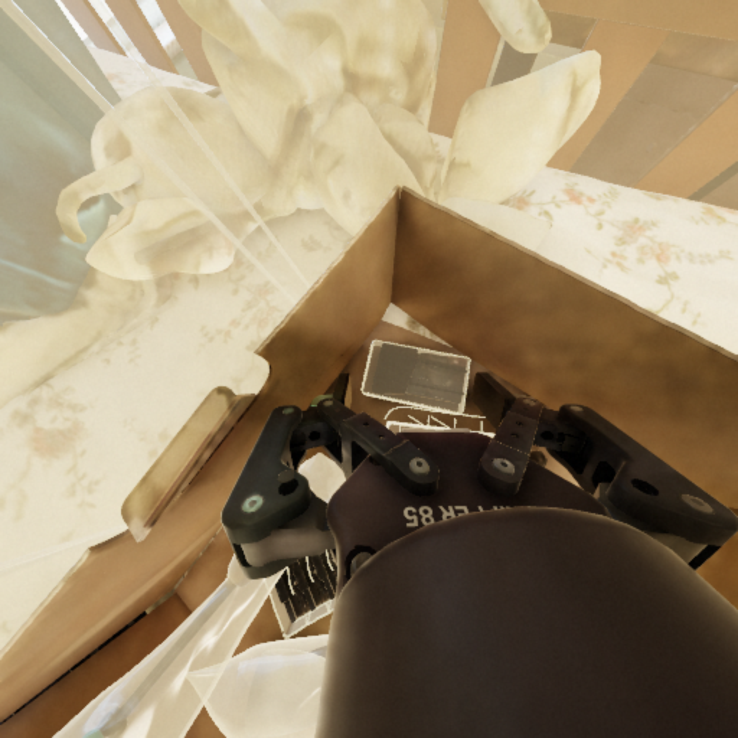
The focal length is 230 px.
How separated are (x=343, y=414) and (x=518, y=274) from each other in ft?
0.32

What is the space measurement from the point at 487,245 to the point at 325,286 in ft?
0.23

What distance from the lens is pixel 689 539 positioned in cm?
6.2

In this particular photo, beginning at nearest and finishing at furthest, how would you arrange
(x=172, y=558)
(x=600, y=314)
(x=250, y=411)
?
(x=600, y=314) < (x=250, y=411) < (x=172, y=558)

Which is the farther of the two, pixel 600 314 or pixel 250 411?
pixel 250 411

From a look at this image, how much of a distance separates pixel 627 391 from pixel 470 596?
0.14 m

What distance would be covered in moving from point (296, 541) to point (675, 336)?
139mm

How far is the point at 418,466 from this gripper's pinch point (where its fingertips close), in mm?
103

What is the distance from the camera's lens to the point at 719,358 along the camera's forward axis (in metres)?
0.07

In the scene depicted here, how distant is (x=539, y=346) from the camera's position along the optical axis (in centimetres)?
12.2

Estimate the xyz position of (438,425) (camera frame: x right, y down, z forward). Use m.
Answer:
(0.053, 0.043, 0.171)

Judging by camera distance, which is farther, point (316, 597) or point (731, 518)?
point (316, 597)

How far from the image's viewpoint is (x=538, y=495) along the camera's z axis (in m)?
0.07

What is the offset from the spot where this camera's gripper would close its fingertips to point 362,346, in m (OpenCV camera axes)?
(-0.035, -0.025, 0.019)

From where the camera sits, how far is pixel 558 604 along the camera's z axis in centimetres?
2.6

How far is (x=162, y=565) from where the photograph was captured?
0.13 meters

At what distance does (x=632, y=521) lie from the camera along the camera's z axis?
66 millimetres

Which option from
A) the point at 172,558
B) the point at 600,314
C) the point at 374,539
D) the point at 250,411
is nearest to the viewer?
the point at 374,539

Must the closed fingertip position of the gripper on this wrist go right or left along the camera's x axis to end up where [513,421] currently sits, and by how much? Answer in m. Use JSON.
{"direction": "right", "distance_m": 0.029}

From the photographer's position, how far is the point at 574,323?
97mm

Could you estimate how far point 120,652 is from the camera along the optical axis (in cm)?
12.5

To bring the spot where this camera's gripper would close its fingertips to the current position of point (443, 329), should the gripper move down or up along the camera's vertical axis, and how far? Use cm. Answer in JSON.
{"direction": "up", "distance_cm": 3.6}

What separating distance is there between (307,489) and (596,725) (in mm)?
64

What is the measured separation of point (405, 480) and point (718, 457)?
0.515 ft

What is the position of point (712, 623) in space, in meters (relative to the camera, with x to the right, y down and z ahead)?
(0.039, 0.029, 0.026)

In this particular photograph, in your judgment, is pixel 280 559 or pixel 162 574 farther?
pixel 162 574

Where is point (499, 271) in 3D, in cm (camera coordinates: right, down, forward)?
(5.8, -4.3, 10.1)
